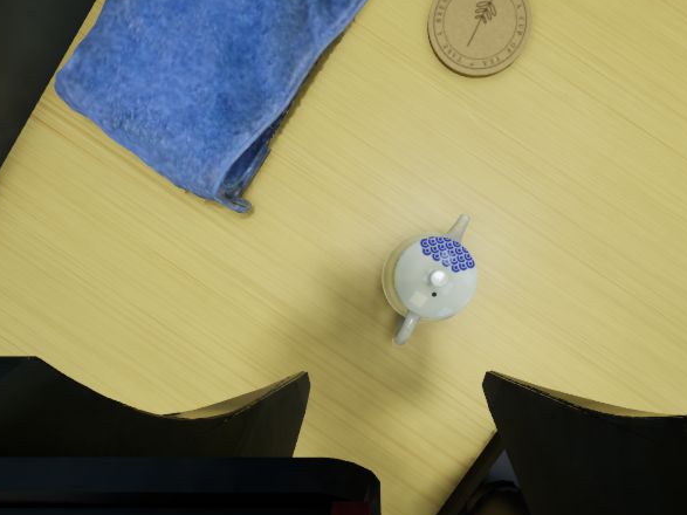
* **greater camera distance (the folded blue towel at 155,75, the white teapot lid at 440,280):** The folded blue towel
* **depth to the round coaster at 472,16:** 11 in
